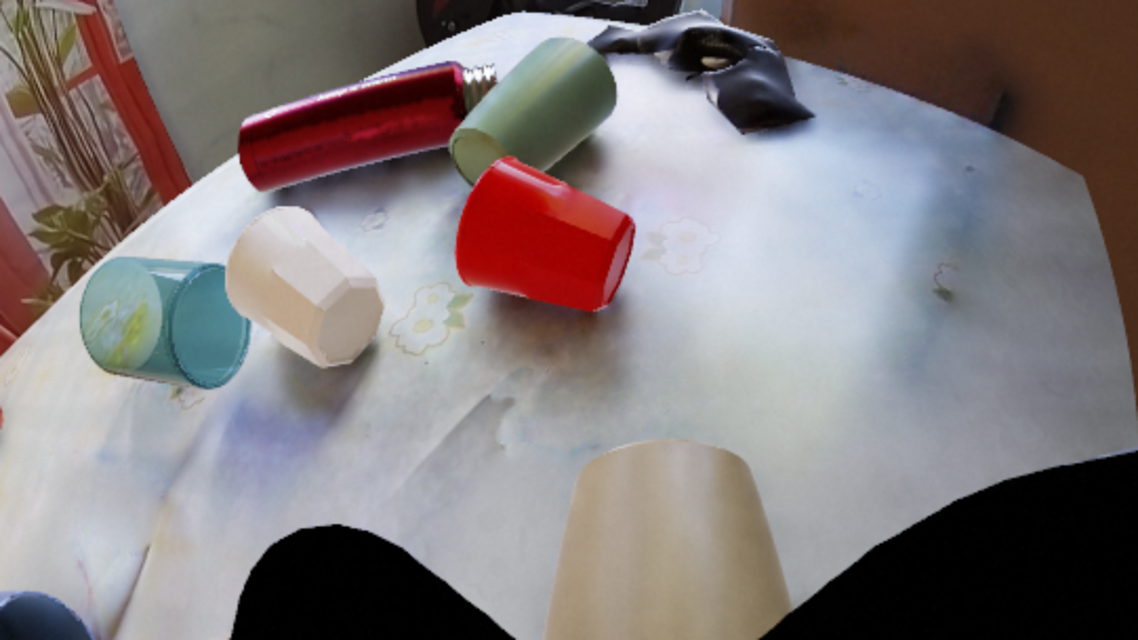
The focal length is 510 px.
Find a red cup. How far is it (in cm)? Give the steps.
Pixel: (579, 241)
Opposite edges: (525, 296), (563, 182)
Size in the image = √((563 - 525)² + (296 - 182)²) = 120 px
Actual size ≈ 5.3 cm
Depth = focal length × actual size / size in the image = 510 × 5.3 / 120 = 22.5 cm
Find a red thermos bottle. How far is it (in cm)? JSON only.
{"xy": [270, 142], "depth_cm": 28.2}
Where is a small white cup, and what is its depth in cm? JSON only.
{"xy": [316, 287], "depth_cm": 18.8}
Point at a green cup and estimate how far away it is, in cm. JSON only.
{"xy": [562, 72], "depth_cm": 28.8}
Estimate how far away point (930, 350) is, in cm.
22.7
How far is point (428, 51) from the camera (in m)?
0.50
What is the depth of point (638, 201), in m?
0.30
